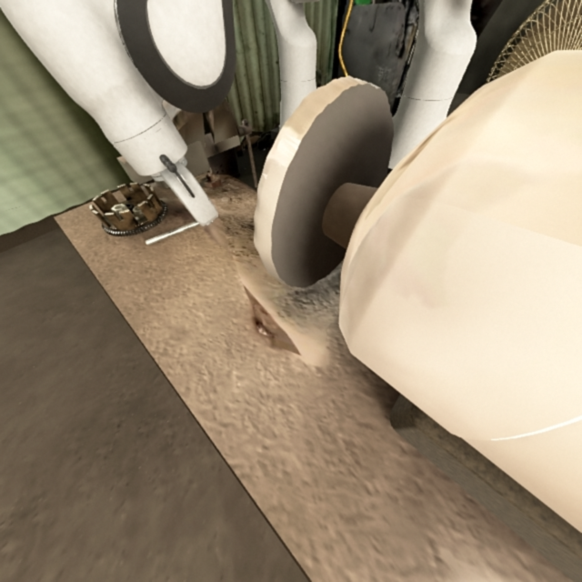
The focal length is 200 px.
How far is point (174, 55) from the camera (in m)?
0.182
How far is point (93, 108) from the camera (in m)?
0.240
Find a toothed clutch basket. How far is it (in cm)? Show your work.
Pixel: (139, 225)
Opposite edges: (102, 227), (155, 191)
Size in the image = sqrt((155 - 102)^2 + (227 - 191)^2) = 64 px
True size ≈ 11.5 cm
Distance = focal length * true size / size in the image = 200 * 11.5 / 64 = 35.9 cm
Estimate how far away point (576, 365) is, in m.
0.061
